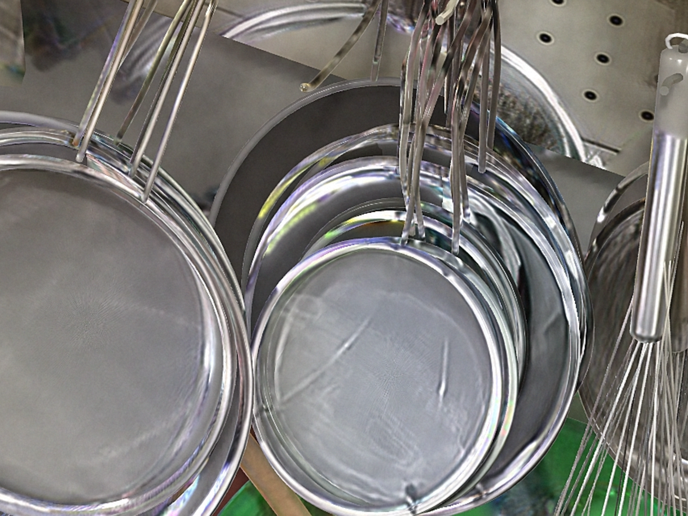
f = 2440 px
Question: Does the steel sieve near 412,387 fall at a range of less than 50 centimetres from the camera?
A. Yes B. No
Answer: B.

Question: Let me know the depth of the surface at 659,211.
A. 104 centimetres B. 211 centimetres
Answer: A.

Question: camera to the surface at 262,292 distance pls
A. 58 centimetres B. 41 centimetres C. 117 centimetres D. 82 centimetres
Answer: C.

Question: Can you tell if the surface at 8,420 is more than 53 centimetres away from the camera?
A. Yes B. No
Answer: A.

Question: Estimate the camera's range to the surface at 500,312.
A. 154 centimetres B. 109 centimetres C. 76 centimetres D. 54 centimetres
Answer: B.

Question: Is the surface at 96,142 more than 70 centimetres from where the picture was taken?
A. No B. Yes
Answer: B.

